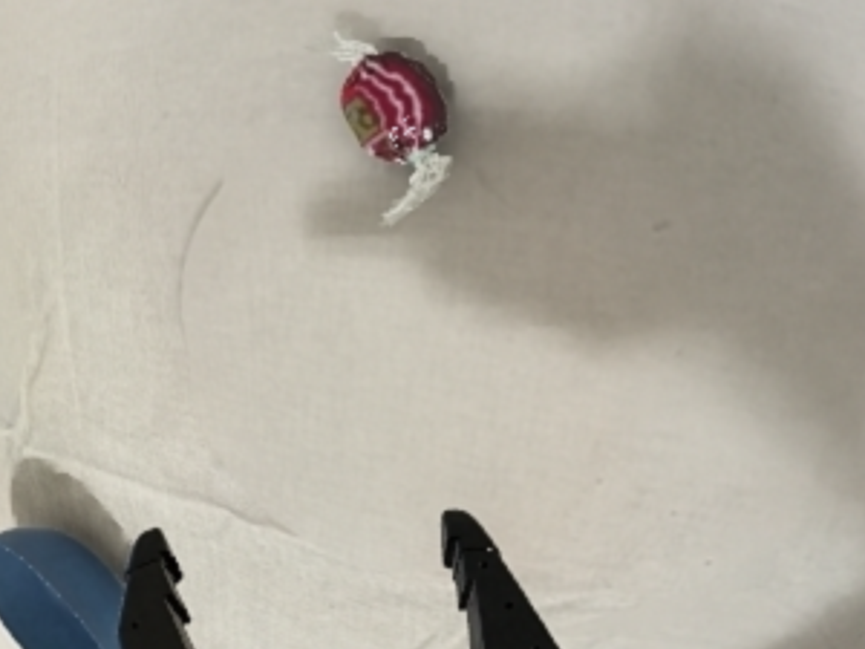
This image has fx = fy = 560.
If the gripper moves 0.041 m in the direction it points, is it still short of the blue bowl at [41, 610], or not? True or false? true
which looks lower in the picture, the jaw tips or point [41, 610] point [41, 610]
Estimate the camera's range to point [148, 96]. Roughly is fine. 0.17 m
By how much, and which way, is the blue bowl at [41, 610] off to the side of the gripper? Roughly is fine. left 0.22 m
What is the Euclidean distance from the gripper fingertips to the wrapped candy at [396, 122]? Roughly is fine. 0.10 m
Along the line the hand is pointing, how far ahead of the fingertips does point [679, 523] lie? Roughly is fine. 0.02 m
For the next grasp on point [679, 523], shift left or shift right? right
